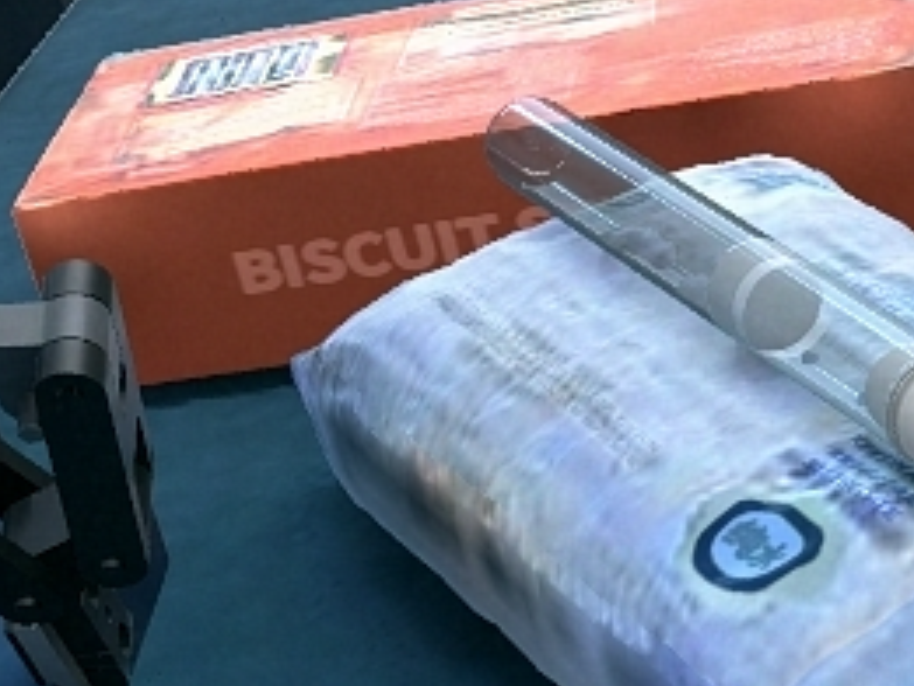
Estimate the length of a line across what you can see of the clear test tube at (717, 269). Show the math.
Physical size ≈ 2.0 cm
Edge pixels: (690, 310), (749, 224)
Size in pixels = sqrt((749 - 690)^2 + (310 - 224)^2) = 104 px
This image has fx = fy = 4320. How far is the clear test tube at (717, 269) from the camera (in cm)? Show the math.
Distance = focal length * physical size / size in pixels = 4320 * 2.0 / 104 = 83.1 cm
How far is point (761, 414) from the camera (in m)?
0.788
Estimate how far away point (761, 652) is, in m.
0.733
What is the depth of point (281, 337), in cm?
99.9
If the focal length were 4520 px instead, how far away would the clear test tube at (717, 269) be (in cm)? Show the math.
Distance = focal length * physical size / size in pixels = 4520 * 2.0 / 104 = 86.9 cm
